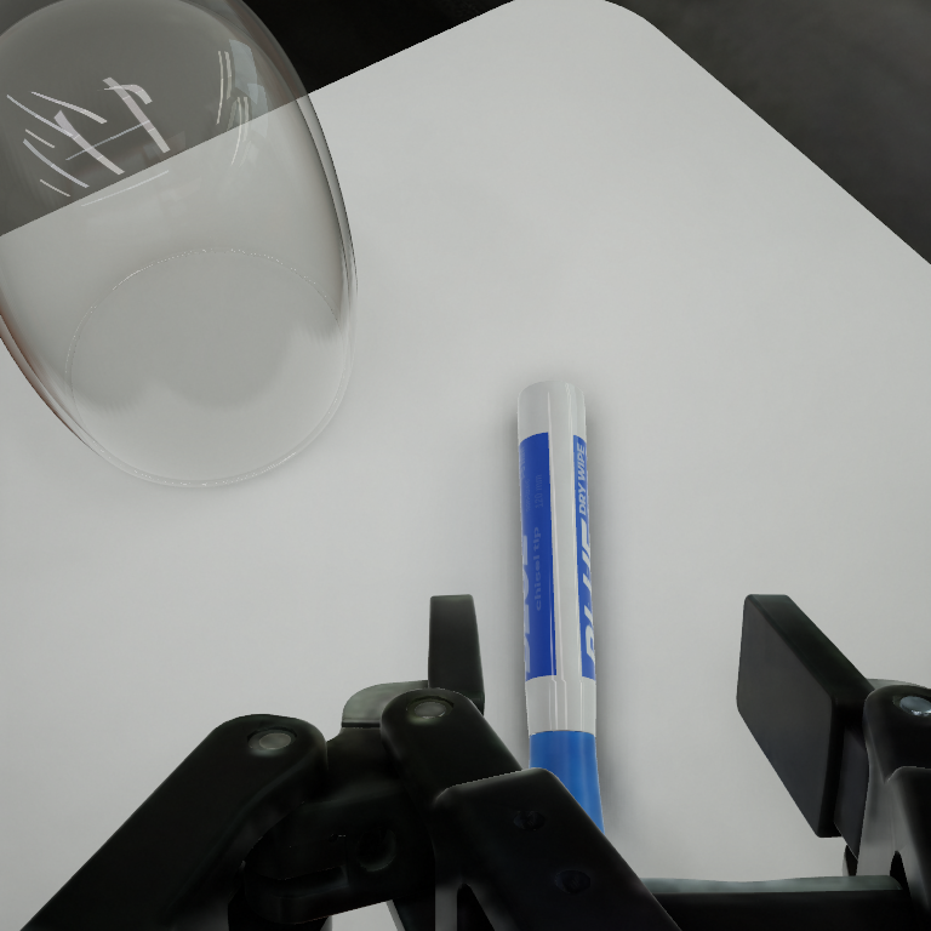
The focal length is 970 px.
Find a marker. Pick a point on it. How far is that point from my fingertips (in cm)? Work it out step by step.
Where the fingertips would meet: pixel (603, 641), depth ≈ 16.8 cm
Marker: pixel (552, 468), depth ≈ 25.1 cm
Forward = object depth − fingertip depth = 25.1 − 16.8 = 8.3 cm
Right of the fingertips ≈ -0.1 cm
Down from the fingertips ≈ -3.0 cm
Straight-line distance = √(forward² + right² + down²) = √(8.3² + (-0.1)² + (-3.0)²) = 8.8 cm
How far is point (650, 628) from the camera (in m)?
0.253
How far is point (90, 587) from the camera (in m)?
0.251
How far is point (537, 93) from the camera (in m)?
0.334
